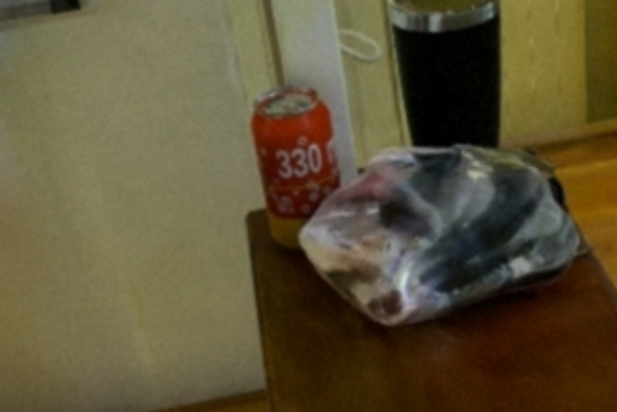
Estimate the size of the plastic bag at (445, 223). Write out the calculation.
Real span ≈ 21.1 cm
Opposite edges: (312, 263), (562, 188)
Apparent span = √((562 - 312)² + (263 - 188)²) = 261 px
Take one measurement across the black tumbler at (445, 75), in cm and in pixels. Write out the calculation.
Real span ≈ 8.3 cm
Opposite edges: (400, 80), (502, 69)
Apparent span = √((502 - 400)² + (80 - 69)²) = 103 px
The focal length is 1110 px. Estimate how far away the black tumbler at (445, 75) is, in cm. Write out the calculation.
Distance from the camera = focal length · real span / apparent span = 1110 · 8.3 / 103 = 89.4 cm
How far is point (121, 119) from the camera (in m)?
2.071
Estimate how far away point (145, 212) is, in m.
2.187
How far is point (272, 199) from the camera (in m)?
0.906
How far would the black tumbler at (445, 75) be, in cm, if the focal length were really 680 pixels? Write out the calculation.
Distance from the camera = focal length · real span / apparent span = 680 · 8.3 / 103 = 54.8 cm
